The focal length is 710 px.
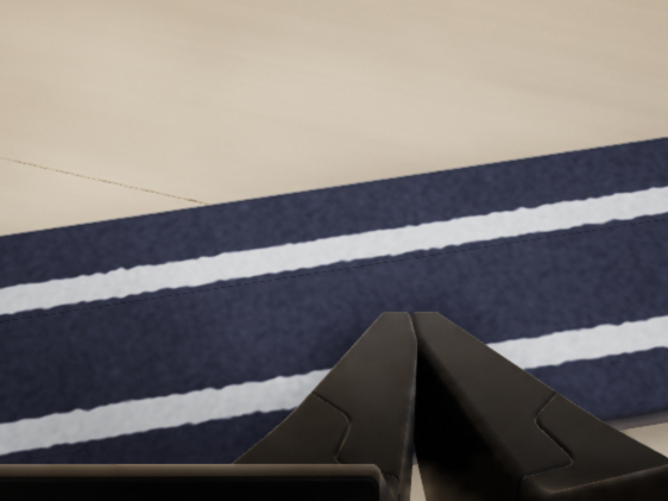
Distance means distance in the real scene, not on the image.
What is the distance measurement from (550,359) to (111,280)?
0.078 m

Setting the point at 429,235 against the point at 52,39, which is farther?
the point at 52,39

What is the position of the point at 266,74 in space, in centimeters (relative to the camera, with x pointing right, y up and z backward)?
(-1.7, 4.5, -18.1)

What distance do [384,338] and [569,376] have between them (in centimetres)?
4.2

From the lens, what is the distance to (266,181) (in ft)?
0.558

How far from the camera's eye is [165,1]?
0.190 meters

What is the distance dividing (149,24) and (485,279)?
117 mm

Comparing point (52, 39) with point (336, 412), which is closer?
point (336, 412)

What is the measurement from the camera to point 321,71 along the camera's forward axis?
18.1 centimetres

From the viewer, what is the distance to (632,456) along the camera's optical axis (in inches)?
2.39

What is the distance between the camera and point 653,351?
0.119 m

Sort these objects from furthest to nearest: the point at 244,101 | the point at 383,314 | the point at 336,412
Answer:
1. the point at 244,101
2. the point at 383,314
3. the point at 336,412

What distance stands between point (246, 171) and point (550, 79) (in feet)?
0.262

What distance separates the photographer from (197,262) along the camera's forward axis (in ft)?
0.417

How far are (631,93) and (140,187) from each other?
12.3 cm

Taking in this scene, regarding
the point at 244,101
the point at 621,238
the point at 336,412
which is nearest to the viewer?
the point at 336,412

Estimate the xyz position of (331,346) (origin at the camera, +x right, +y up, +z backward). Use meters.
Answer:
(0.000, -0.016, -0.121)

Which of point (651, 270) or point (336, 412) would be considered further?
point (651, 270)

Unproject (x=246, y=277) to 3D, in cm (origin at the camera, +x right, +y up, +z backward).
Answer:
(-1.5, -0.5, -12.6)

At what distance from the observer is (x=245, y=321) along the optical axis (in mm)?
123

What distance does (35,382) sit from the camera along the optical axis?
121mm

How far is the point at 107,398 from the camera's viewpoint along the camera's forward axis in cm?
11.9

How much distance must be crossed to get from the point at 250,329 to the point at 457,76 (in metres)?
0.092
